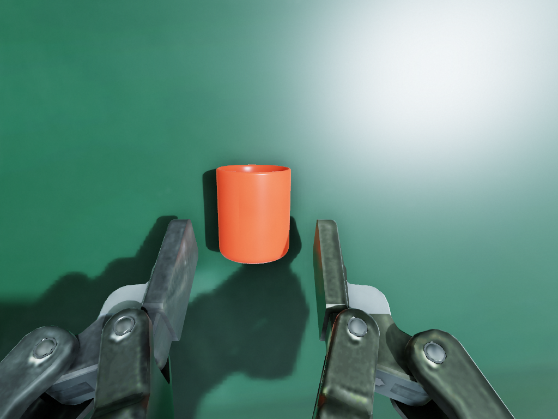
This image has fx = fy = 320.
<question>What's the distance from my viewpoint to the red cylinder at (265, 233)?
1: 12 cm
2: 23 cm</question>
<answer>1</answer>
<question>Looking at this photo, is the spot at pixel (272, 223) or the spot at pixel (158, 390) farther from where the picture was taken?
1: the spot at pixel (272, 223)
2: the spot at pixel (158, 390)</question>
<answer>1</answer>
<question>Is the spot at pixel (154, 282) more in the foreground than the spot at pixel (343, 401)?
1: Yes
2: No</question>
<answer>2</answer>
